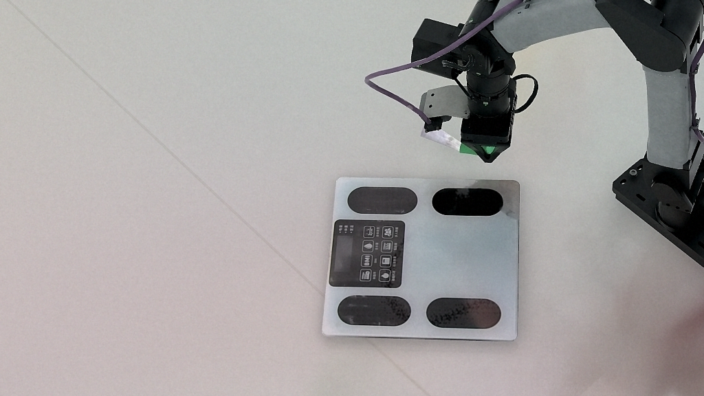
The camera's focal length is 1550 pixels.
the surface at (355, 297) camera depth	2.10 meters
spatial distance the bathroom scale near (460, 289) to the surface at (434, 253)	0.07 meters
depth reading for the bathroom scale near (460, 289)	2.09 meters
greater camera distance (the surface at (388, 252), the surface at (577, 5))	the surface at (388, 252)
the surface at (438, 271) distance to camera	2.11 meters
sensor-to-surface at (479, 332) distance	2.05 meters
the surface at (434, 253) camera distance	2.13 meters
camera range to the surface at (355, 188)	2.20 meters
